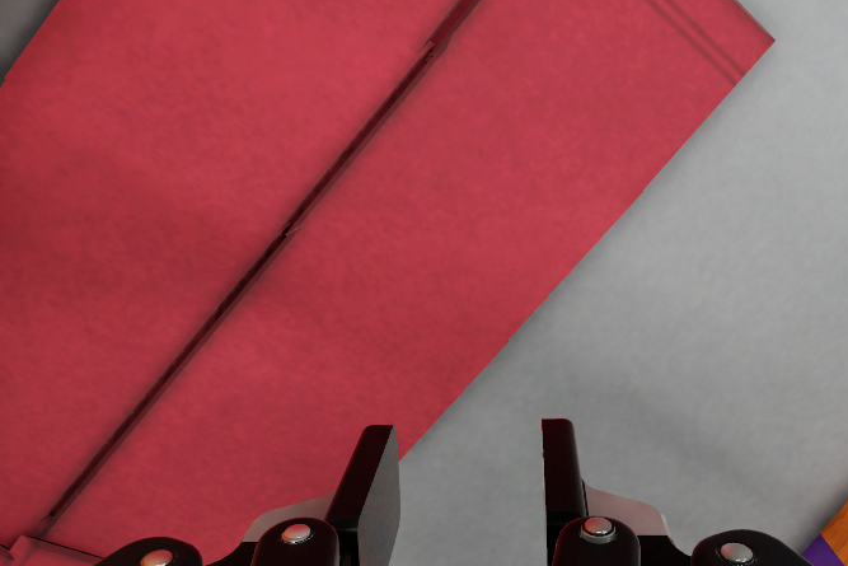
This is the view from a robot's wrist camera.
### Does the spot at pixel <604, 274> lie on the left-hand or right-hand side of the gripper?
right

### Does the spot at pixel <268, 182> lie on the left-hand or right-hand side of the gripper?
left

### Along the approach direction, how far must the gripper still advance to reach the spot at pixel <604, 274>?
about 130 mm

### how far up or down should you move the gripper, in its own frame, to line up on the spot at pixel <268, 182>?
46 mm up

